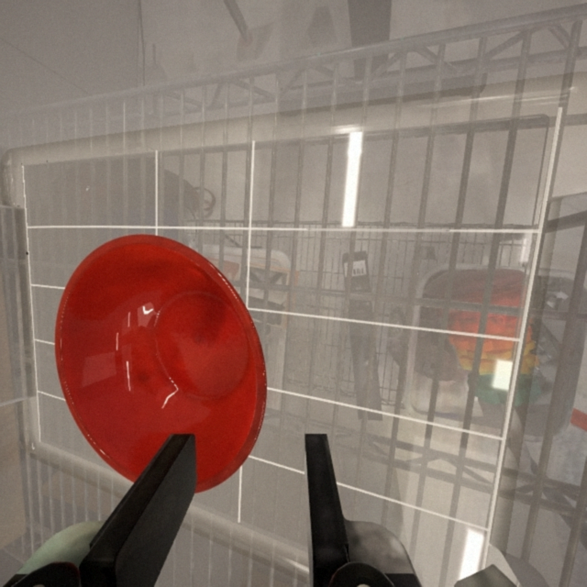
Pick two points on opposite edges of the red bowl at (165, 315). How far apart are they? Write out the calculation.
True span: about 15.7 cm
Edges: (118, 237), (203, 491)
Span in the image = sqrt((203 - 118)^2 + (491 - 237)^2) = 268 px
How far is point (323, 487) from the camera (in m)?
0.061
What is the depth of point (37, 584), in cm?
4.0
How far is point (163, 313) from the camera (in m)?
0.207
